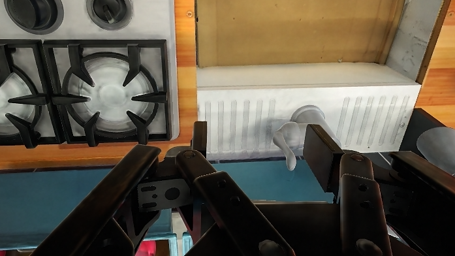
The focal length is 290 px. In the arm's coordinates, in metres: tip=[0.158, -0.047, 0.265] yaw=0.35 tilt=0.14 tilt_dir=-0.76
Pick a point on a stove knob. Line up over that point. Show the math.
Stove knob: at (27, 0)
Going straight down, the gripper lands at: (215, 27)
Error right in the picture ≈ -0.202 m
Error up in the picture ≈ 0.049 m
Picture right, in the arm's axes = (cos(yaw), sin(yaw)) = (cos(0.35), sin(0.35)) = (0.939, 0.343)
Picture up, in the arm's axes = (-sin(yaw), cos(yaw)) = (-0.343, 0.939)
Move = error right × picture right + error up × picture up = -0.202 × (0.939, 0.343) + 0.049 × (-0.343, 0.939) = (-0.206, -0.023) m
Goal = tip + move = (0.158, -0.047) + (-0.206, -0.023) = (-0.048, -0.070) m
Distance to move = √((-0.206)² + (-0.023)²) = 0.207 m
Lined up already (within 0.02 m)? 0.207 ≥ 0.02, so no
